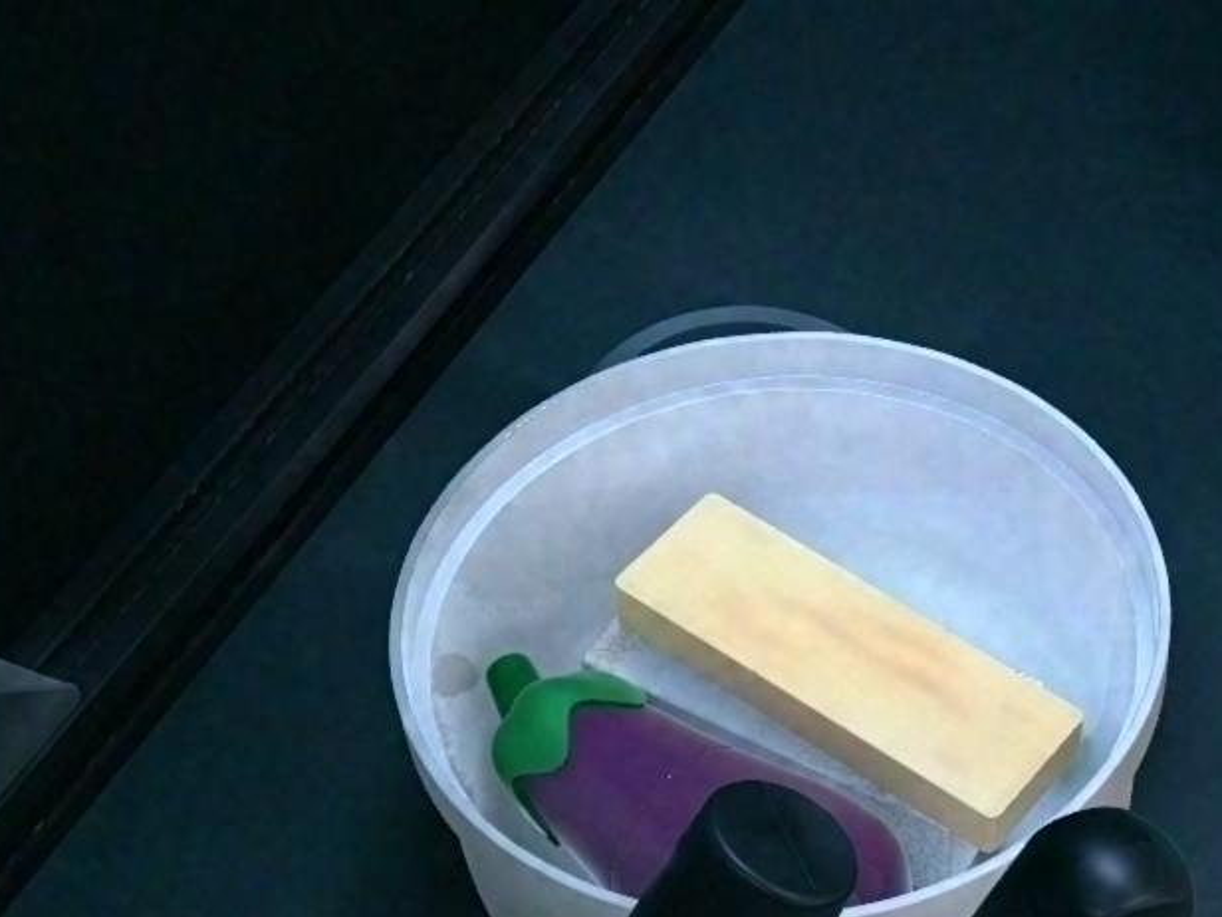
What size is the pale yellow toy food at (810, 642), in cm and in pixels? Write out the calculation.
True size ≈ 7.7 cm
Edges: (652, 544), (1047, 790)
Size in the image = √((1047 − 652)² + (790 − 544)²) = 465 px
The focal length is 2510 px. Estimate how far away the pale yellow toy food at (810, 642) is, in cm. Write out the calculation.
Distance from the camera = focal length × true size ÷ size in the image = 2510 × 7.7 ÷ 465 = 41.6 cm
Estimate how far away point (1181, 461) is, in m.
0.473
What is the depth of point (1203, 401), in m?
0.484
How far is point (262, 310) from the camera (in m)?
0.480
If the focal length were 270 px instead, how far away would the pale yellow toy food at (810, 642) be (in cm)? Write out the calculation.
Distance from the camera = focal length × true size ÷ size in the image = 270 × 7.7 ÷ 465 = 4.5 cm
